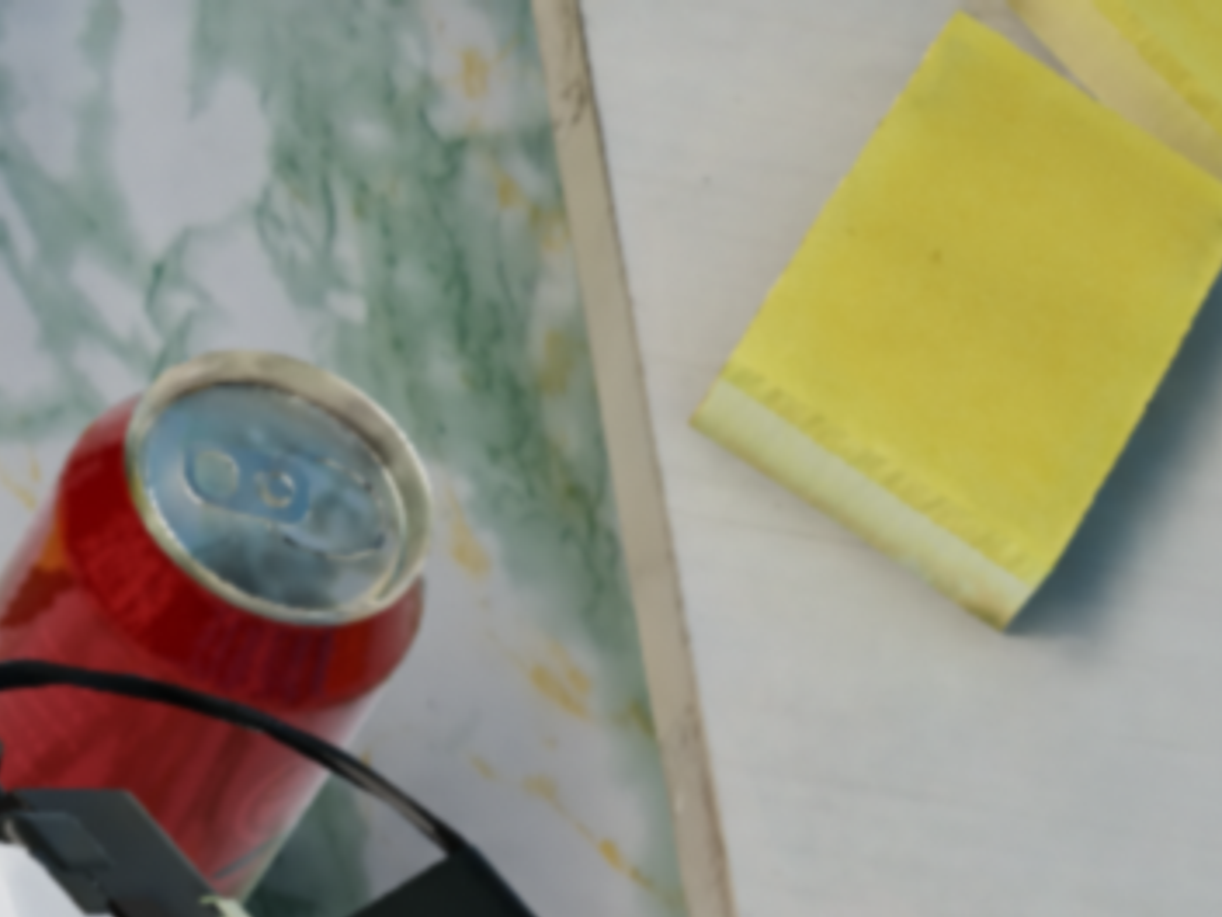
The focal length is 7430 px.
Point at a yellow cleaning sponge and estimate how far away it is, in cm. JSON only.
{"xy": [1091, 237], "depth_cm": 136.8}
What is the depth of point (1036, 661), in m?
1.330
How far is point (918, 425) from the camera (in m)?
1.323
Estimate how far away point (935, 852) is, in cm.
129.4
